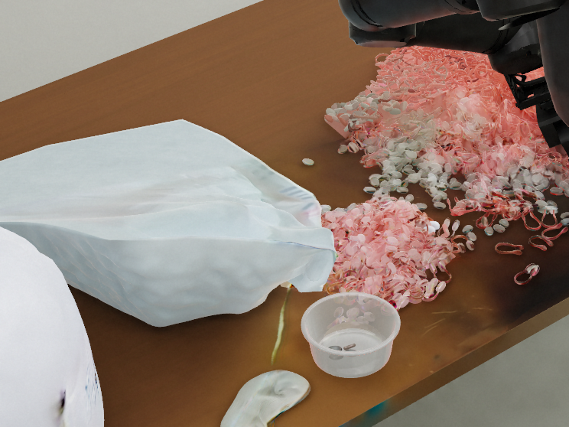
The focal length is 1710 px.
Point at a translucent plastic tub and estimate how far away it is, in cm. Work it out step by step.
Position in the image: (349, 310)
Edge pixels: (303, 335), (396, 335)
Apparent size = 396 - 303 = 93 px
Real size ≈ 11.1 cm
Distance from the camera = focal length * real size / apparent size = 1710 * 11.1 / 93 = 204.1 cm
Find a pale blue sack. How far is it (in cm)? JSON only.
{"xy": [149, 253], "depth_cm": 197.3}
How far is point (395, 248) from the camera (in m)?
2.241
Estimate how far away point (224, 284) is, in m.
2.071
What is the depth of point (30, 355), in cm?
177.8
